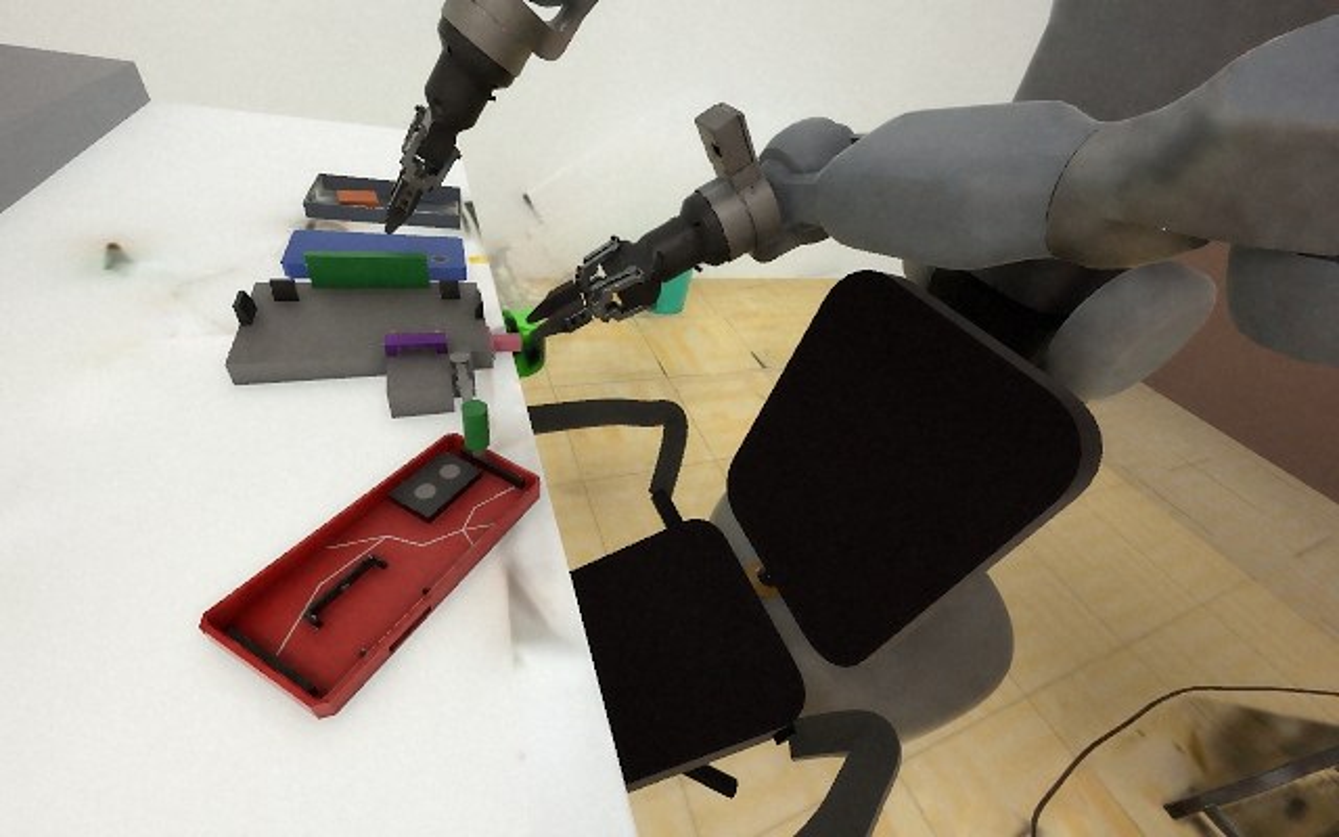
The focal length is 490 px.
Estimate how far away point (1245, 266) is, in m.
0.210
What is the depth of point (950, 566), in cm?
49.8
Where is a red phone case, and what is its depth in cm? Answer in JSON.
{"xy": [394, 559], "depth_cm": 30.0}
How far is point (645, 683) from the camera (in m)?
0.609
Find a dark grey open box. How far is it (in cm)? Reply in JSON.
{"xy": [327, 191], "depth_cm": 66.2}
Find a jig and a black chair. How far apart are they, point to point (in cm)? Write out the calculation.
Jig: at (369, 300), depth ≈ 46.4 cm
Black chair: at (831, 471), depth ≈ 63.1 cm
Gap across the image ≈ 52.3 cm
Depth gap = 63.1 − 46.4 = 16.7 cm
Distance = √(gap across the image² + depth gap²) = √(52.3² + 16.7²) = 54.9 cm
